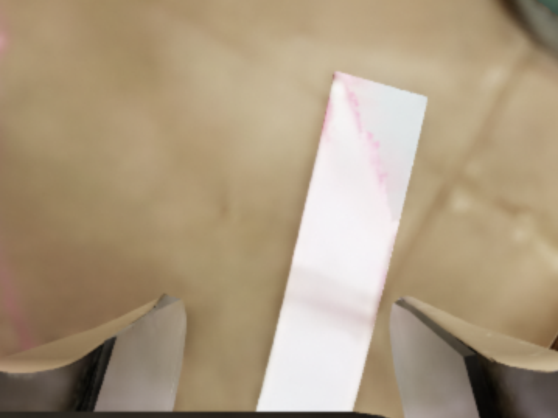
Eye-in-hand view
How far is the white strip at x=308, y=327 located from the spot at pixel x=341, y=181? I need it in centimetres. Round it.
Answer: ~5 cm
How far is the white strip at x=308, y=327 from where the picture was taken? I need it in centimetres. Round it.
Answer: ~19 cm
Say which is nearer to the lens: the spot at pixel x=387, y=181 or the spot at pixel x=149, y=347.
Answer: The spot at pixel x=149, y=347
Compare the depth of the spot at pixel x=353, y=125 and the spot at pixel x=529, y=359; which is closer to the camera?
Answer: The spot at pixel x=529, y=359
How far away from the viewer does the spot at pixel x=364, y=146 sit? I need it in centimetres. Round it.
Answer: ~19 cm
